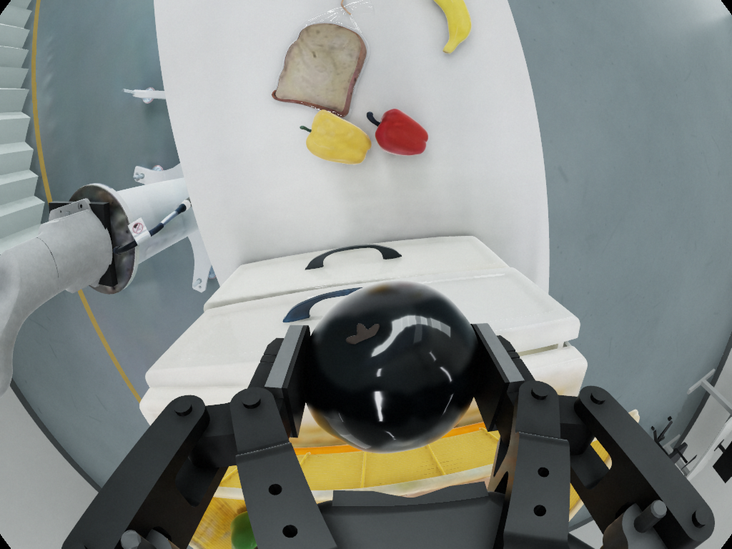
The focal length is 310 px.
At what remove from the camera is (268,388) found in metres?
0.078

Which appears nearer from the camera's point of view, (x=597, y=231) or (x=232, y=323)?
(x=232, y=323)

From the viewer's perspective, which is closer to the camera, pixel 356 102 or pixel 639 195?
pixel 356 102

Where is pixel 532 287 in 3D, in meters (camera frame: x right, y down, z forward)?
(0.172, 0.013, 0.288)

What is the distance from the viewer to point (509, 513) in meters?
0.037

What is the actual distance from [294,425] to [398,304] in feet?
0.161

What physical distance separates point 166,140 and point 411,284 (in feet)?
4.677

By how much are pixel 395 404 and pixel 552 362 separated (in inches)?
8.02

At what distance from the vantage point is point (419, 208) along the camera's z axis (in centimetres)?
47.6

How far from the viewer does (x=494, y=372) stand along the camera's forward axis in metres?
0.087

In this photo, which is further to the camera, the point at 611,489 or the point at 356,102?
the point at 356,102

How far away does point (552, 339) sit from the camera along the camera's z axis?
0.227 metres

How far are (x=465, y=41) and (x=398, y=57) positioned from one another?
115 millimetres

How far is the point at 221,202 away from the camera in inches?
18.10

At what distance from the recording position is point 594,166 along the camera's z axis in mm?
1151

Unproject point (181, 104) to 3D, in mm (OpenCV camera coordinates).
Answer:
(-305, -282, 393)

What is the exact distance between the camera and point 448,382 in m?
0.083
